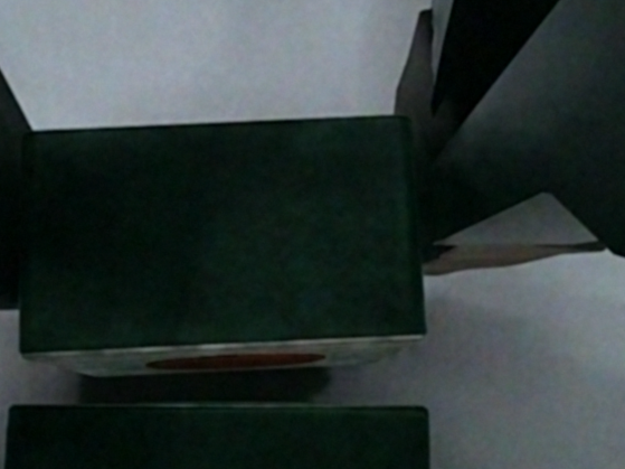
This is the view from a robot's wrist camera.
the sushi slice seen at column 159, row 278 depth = 7.7 cm
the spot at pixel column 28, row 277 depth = 7.6 cm
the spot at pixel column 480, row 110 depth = 6.3 cm
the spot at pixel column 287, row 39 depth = 13.4 cm
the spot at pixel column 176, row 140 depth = 7.9 cm
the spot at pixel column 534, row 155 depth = 5.0 cm
